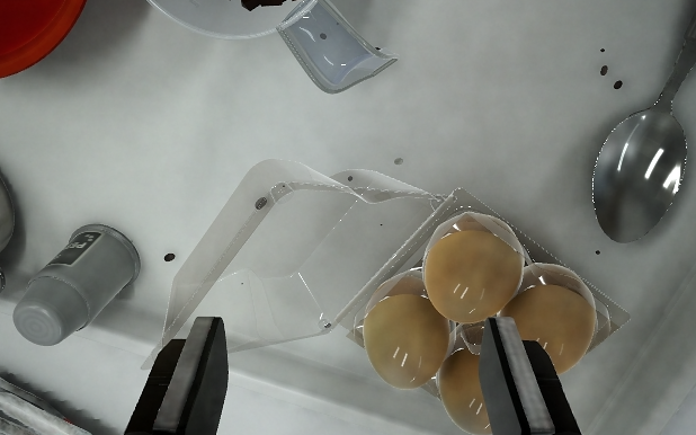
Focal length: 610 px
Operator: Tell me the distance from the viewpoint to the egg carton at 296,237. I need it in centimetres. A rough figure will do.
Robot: About 28cm.
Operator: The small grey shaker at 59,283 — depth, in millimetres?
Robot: 320mm from the camera.
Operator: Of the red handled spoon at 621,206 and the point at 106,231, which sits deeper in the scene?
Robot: The point at 106,231 is further.
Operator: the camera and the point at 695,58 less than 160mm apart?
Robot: No.
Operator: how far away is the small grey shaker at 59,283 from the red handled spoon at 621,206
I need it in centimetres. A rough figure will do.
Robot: Just about 29cm.
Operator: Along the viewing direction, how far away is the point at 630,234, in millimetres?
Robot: That's 287mm.
